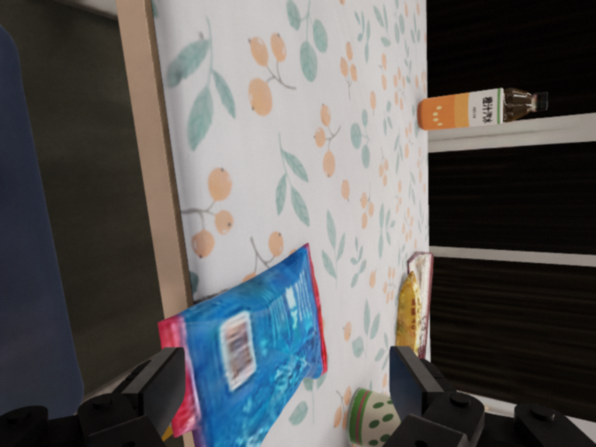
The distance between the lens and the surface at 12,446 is 8.1 cm.
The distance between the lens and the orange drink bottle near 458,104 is 66.4 cm.
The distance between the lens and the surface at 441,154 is 101.6 cm.
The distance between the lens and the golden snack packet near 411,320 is 60.5 cm.
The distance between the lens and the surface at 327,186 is 36.9 cm.
